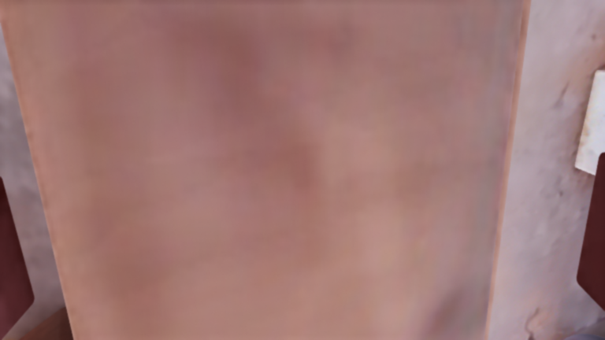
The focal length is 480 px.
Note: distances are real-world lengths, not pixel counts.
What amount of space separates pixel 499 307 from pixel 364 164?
1.31m

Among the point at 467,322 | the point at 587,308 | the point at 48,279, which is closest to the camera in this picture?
the point at 467,322

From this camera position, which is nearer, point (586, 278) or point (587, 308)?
point (586, 278)

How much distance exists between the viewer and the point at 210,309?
0.07 m

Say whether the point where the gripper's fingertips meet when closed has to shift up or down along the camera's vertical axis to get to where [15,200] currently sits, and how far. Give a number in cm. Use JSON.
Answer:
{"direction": "down", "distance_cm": 3.4}

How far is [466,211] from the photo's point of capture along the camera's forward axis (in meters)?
0.09

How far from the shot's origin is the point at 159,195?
0.07 meters

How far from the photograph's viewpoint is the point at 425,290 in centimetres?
9.1

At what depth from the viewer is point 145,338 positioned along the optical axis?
7.0 cm

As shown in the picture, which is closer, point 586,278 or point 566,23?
point 586,278

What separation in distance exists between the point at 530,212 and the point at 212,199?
1247 mm

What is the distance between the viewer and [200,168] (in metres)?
0.07

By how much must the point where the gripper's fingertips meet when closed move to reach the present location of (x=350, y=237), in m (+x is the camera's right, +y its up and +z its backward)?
(0.008, -0.002, -0.003)

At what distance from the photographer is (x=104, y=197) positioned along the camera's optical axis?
0.06 metres

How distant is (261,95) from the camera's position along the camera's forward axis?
0.218ft

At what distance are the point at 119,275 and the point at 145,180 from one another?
0.01 m

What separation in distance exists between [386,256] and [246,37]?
0.148 ft

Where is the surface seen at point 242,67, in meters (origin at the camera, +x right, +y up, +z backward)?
(-0.008, 0.014, -0.064)

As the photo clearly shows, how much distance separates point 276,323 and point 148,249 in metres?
0.03

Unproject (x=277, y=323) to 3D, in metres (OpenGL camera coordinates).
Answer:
(-0.004, -0.025, -0.079)

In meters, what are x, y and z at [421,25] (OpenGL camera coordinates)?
(0.018, 0.022, -0.073)

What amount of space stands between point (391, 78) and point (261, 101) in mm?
21

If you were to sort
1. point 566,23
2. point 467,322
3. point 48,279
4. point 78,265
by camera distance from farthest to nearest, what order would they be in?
1. point 566,23
2. point 48,279
3. point 467,322
4. point 78,265

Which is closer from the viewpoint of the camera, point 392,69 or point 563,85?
point 392,69

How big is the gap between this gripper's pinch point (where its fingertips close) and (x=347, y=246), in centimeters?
0.9

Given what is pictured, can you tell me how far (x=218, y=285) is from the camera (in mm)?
73

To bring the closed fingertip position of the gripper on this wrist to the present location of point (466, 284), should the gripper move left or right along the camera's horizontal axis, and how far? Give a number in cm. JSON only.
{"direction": "right", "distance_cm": 3.3}
